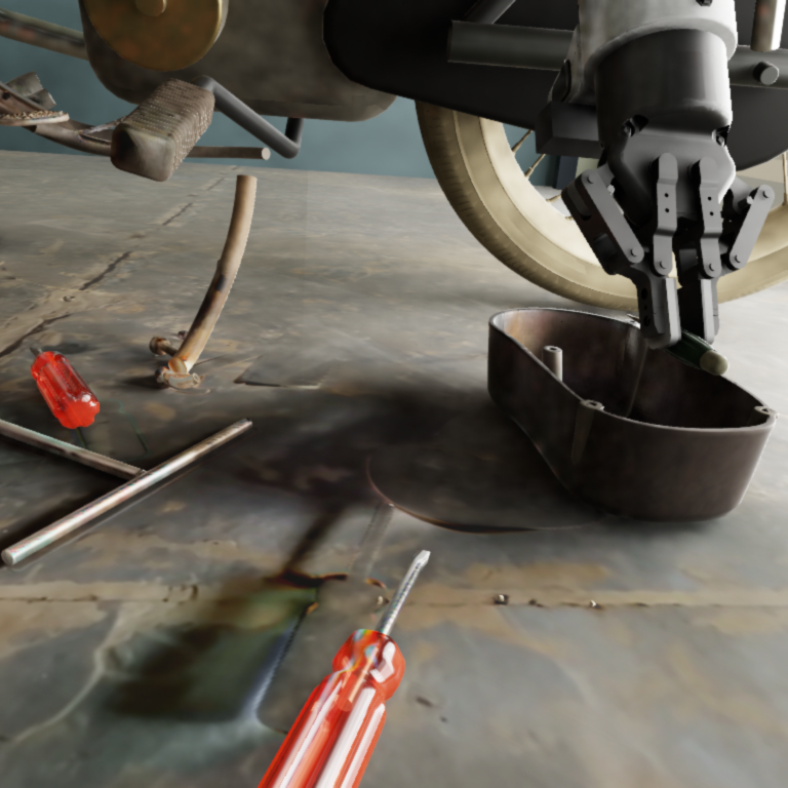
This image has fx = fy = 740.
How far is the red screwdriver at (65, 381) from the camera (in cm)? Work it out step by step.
Actual size ≈ 2.8 cm
Endpoints: (44, 397), (77, 373)
Size in pixels = √((77 - 44)² + (397 - 373)²) = 41 px
Distance from the camera = focal length × actual size / size in pixels = 740 × 2.8 / 41 = 50.5 cm
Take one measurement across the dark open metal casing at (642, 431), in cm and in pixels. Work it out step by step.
Actual size ≈ 20.7 cm
Endpoints: (488, 338), (744, 494)
Size in pixels = √((744 - 488)² + (494 - 338)²) = 300 px
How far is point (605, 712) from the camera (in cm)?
29.0
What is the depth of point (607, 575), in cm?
37.7
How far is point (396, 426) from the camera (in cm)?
53.3
